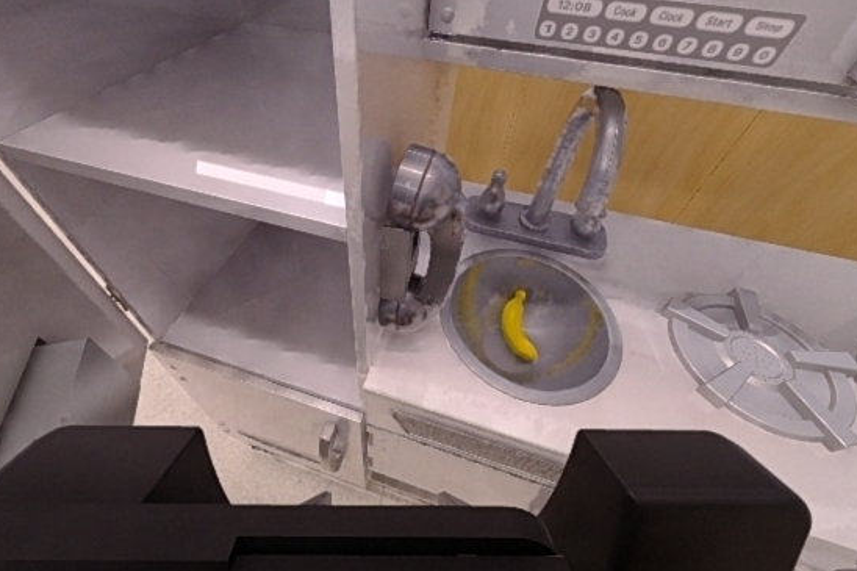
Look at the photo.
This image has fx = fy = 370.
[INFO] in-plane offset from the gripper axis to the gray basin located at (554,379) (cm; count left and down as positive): (-15.3, 7.7)
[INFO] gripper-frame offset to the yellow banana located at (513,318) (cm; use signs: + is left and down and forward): (-12.9, 4.0, 23.3)
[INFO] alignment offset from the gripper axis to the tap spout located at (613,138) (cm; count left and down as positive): (-14.7, -13.3)
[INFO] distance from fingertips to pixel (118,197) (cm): 31.1
